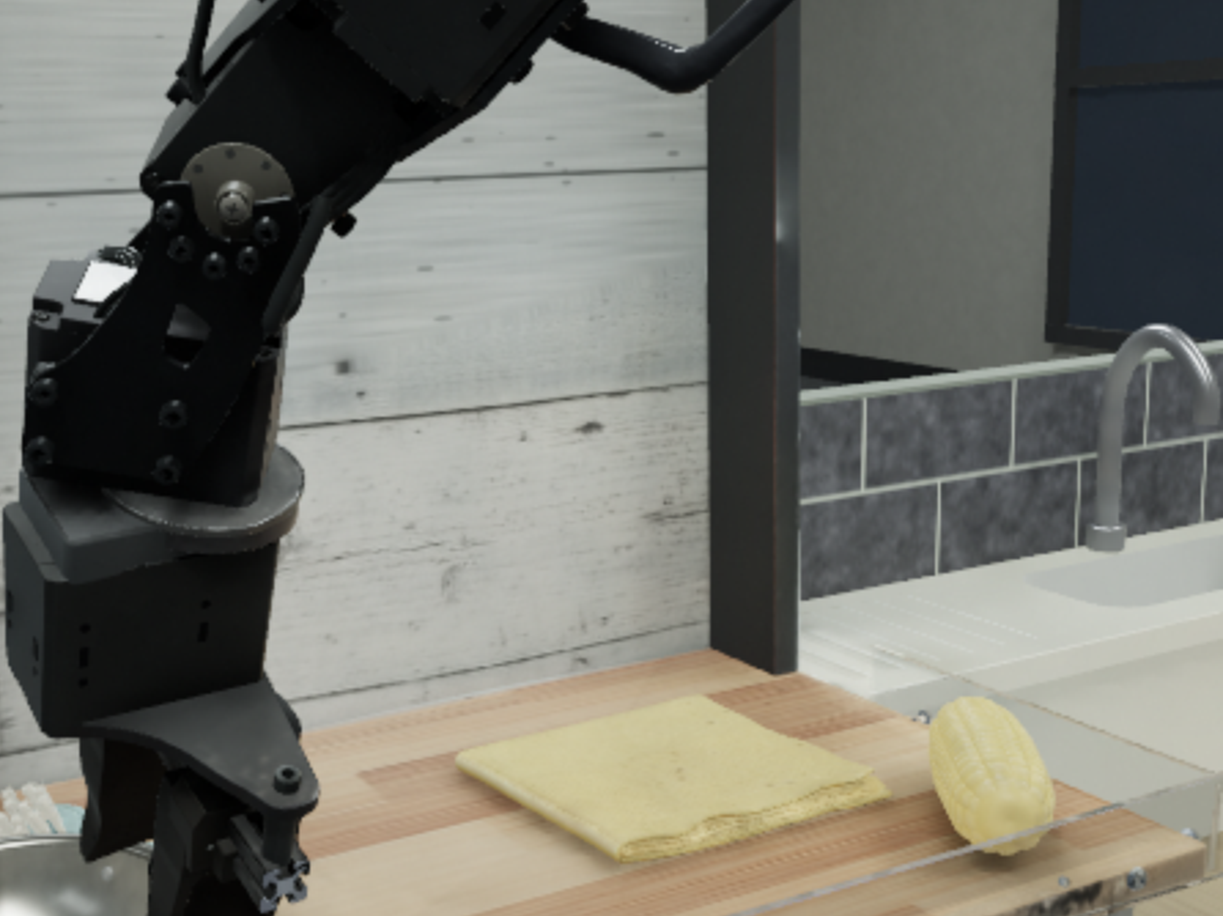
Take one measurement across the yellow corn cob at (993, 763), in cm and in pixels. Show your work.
Real span ≈ 3.3 cm
Edges: (935, 783), (1036, 749)
Apparent span = √((1036 − 935)² + (783 − 749)²) = 107 px
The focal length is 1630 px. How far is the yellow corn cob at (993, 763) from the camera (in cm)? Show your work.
Distance = focal length × real span ÷ apparent span = 1630 × 3.3 ÷ 107 = 50.3 cm
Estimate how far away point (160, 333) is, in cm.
28.4
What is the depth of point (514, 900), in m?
0.48
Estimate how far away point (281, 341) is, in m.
0.30
